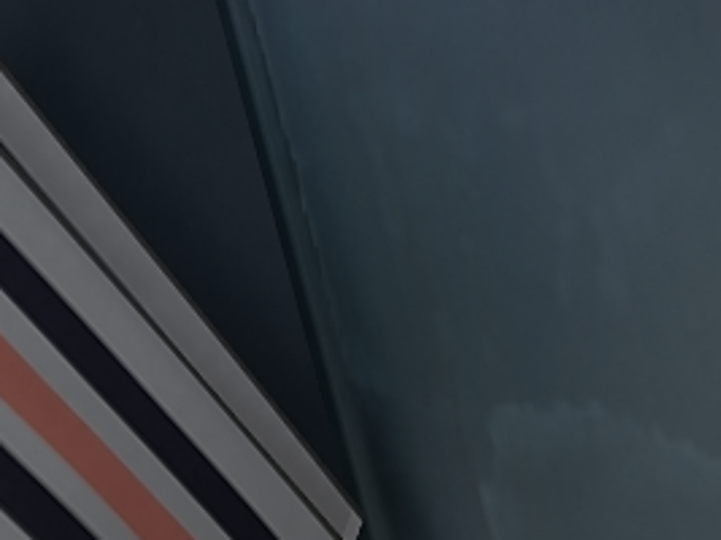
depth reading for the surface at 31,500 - 25.8 cm
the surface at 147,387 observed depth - 28.5 cm
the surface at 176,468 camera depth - 28.9 cm
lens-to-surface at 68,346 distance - 26.9 cm
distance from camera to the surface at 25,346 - 26.0 cm
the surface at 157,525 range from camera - 28.3 cm
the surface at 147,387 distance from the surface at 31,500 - 3.6 cm
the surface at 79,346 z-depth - 27.1 cm
